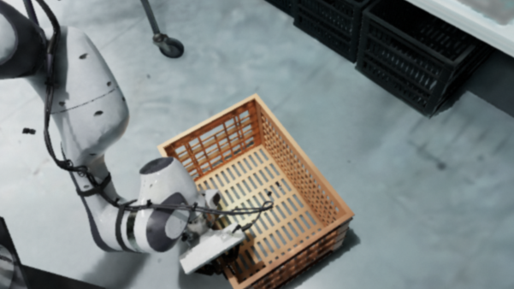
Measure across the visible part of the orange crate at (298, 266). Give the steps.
True size ≈ 51.1 cm
Edges: (219, 112), (304, 270)
Size in pixels = √((304 - 219)² + (270 - 112)²) = 179 px
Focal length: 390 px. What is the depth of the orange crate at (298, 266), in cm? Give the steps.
Depth = focal length × true size / size in pixels = 390 × 51.1 / 179 = 111.3 cm
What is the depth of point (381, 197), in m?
1.252
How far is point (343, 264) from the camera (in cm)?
117.0
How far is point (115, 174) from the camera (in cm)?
139.8
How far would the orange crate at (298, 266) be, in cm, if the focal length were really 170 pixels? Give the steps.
Depth = focal length × true size / size in pixels = 170 × 51.1 / 179 = 48.5 cm
